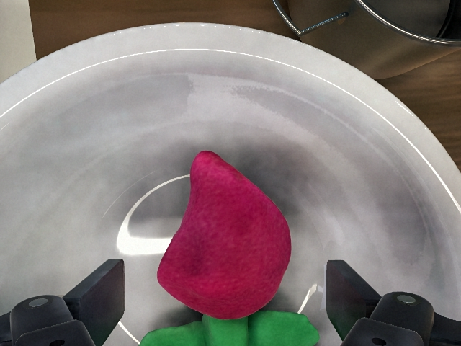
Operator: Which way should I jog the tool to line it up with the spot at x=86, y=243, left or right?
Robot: left
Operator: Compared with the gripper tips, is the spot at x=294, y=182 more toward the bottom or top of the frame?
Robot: top
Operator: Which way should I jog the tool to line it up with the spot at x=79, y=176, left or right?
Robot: left
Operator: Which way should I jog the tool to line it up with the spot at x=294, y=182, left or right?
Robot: right
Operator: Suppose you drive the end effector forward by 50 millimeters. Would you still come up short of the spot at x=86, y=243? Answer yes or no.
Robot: no
